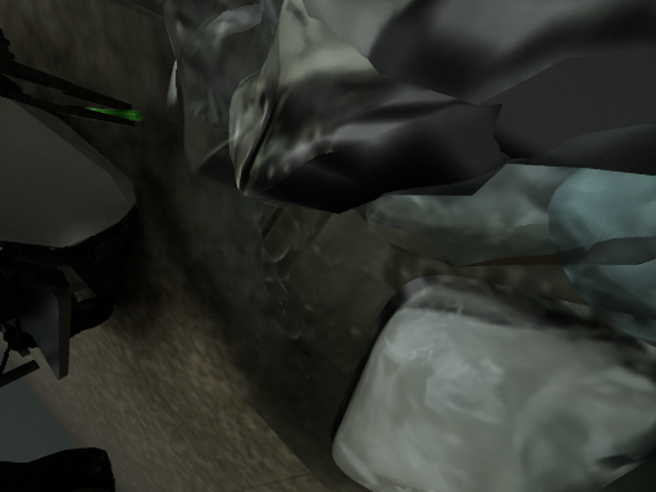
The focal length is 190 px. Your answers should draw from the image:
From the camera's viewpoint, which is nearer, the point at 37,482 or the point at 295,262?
the point at 37,482

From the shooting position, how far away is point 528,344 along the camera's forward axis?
0.149 meters

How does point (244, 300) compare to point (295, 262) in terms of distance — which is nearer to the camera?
point (295, 262)

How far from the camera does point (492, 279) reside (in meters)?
0.180

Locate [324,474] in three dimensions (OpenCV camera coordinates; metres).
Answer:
(-0.006, 0.429, 0.365)

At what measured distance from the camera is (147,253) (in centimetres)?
36.7

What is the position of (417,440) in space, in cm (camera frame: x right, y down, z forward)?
(9.5, 20.6, 20.7)

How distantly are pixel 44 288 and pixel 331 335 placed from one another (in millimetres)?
362

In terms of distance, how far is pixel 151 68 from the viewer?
0.814ft

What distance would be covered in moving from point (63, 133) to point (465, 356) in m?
0.317

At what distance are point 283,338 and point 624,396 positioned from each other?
32.3cm

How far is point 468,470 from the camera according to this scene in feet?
0.624

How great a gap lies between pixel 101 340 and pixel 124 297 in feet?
0.954

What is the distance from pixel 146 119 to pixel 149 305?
14.36 inches

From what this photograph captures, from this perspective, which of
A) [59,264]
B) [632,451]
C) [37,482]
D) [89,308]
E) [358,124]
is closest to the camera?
[358,124]

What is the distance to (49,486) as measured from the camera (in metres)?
0.120

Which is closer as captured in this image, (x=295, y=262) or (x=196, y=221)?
(x=295, y=262)

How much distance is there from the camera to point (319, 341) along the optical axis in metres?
0.277

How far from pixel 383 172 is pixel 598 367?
0.714ft

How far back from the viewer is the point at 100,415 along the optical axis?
2.770 ft

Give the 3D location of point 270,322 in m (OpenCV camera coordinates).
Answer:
(-0.088, 0.118, 0.301)

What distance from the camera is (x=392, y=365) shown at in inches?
7.67

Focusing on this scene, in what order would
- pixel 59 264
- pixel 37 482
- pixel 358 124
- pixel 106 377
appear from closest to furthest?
pixel 358 124, pixel 37 482, pixel 59 264, pixel 106 377
